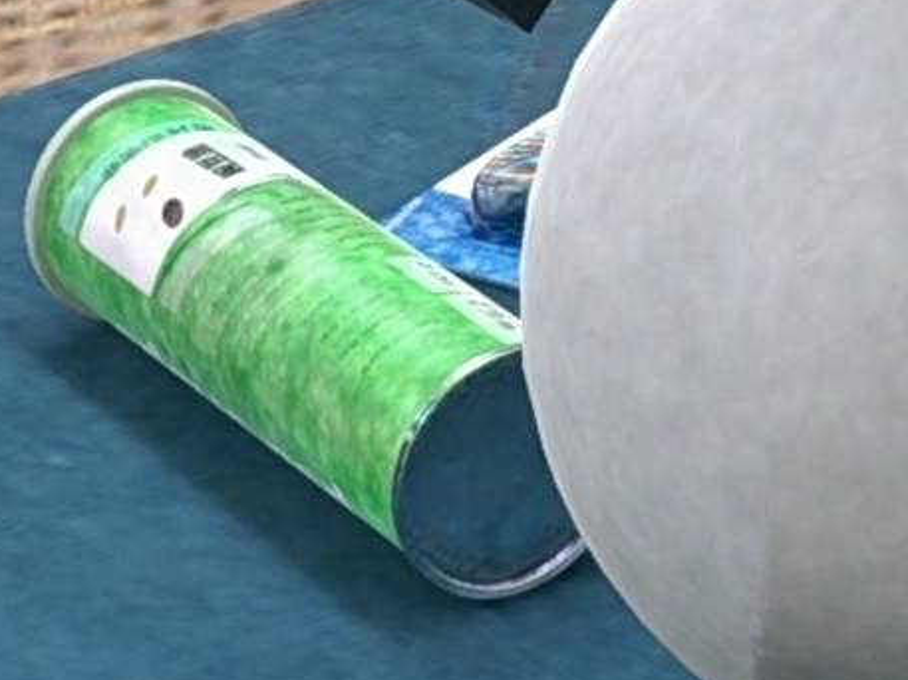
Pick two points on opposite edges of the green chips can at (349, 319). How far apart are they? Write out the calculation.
Real span ≈ 6.3 cm
Endpoints: (256, 436), (409, 245)
Span in the image = √((409 − 256)² + (436 − 245)²) = 245 px
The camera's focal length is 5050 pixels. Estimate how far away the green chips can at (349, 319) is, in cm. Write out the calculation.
Depth = focal length × real span ÷ span in the image = 5050 × 6.3 ÷ 245 = 129.9 cm
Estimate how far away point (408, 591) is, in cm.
126.7
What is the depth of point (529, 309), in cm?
60.7
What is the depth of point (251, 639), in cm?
125.0
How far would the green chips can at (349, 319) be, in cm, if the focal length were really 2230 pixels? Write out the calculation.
Depth = focal length × real span ÷ span in the image = 2230 × 6.3 ÷ 245 = 57.3 cm
